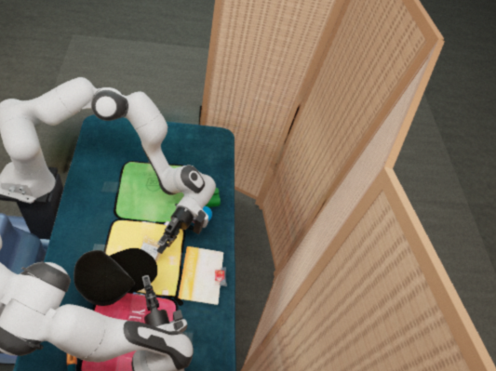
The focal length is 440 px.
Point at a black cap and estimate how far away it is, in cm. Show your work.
Pixel: (91, 269)
Opposite edges: (73, 279), (157, 275)
Size in the image = sqrt((157 - 73)**2 + (279 - 275)**2) = 84 px
Real size ~ 26.6 cm
Depth = focal length * real size / size in the image = 440 * 26.6 / 84 = 139.3 cm
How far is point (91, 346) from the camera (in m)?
1.026
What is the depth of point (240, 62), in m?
2.001
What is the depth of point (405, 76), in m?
1.199
